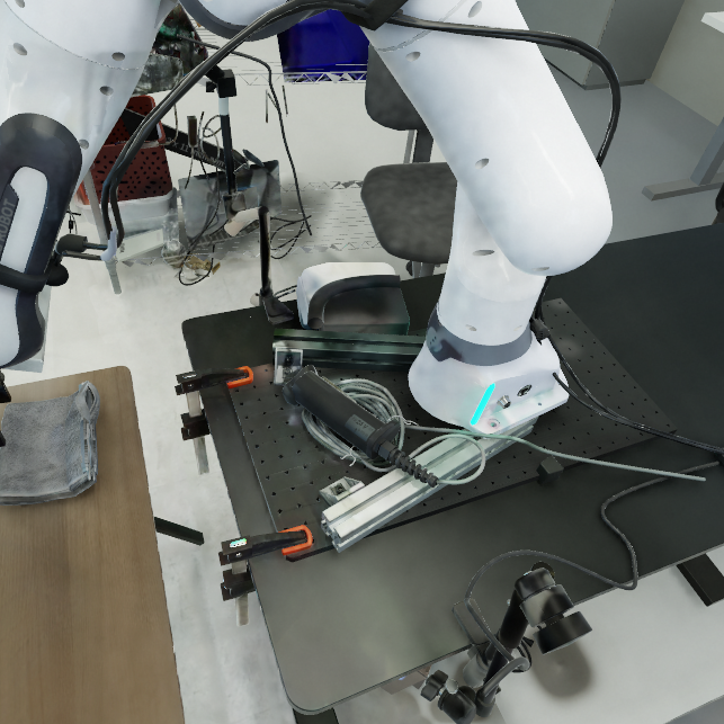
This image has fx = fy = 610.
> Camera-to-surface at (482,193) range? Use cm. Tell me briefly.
The camera is 54.6 centimeters from the surface at (482,193).
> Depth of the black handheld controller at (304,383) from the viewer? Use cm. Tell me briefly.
82.1 centimeters, roughly.
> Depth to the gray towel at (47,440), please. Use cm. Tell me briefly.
Roughly 84.9 centimeters.
